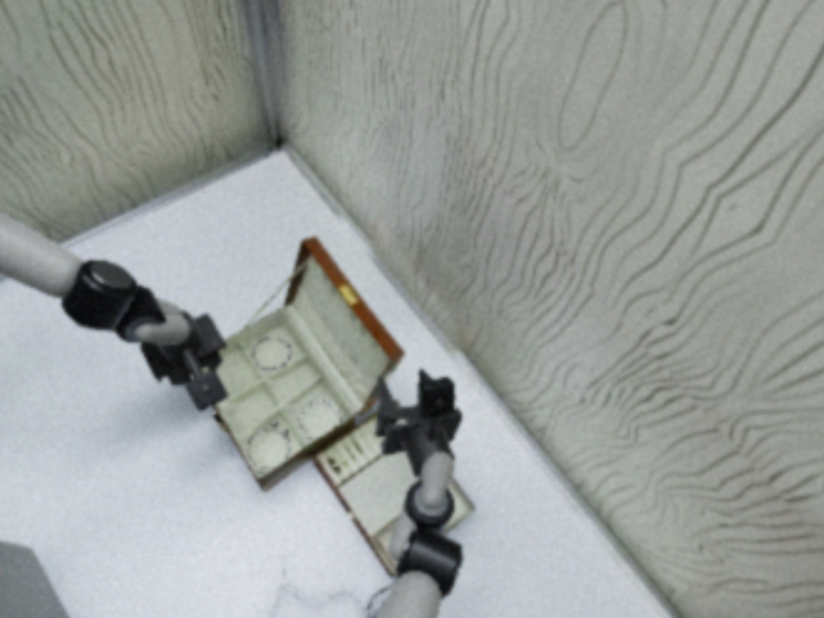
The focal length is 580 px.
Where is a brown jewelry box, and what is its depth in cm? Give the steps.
Position in the image: (343, 371)
Endpoints: (253, 316), (343, 434)
Apparent span = √((343 - 253)² + (434 - 316)²) = 148 px
Physical span ≈ 25.0 cm
Depth = focal length · physical span / apparent span = 580 · 25.0 / 148 = 98.0 cm
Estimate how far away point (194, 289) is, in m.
1.05
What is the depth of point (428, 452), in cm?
70.9
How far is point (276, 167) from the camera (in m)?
1.20
